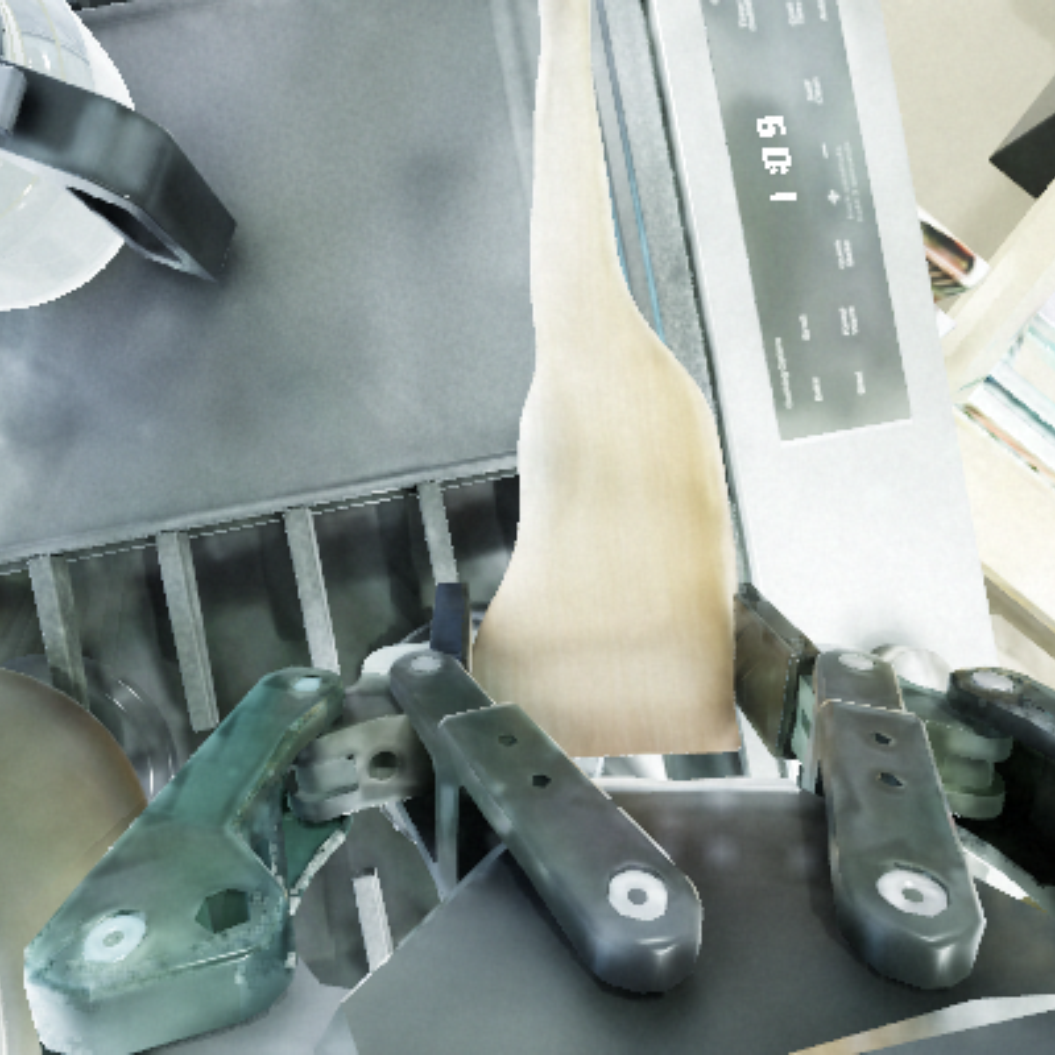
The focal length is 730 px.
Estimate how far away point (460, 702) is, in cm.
10.7
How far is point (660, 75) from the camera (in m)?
0.340
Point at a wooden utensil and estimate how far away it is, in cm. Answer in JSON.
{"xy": [615, 615], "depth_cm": 15.2}
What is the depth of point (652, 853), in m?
0.072
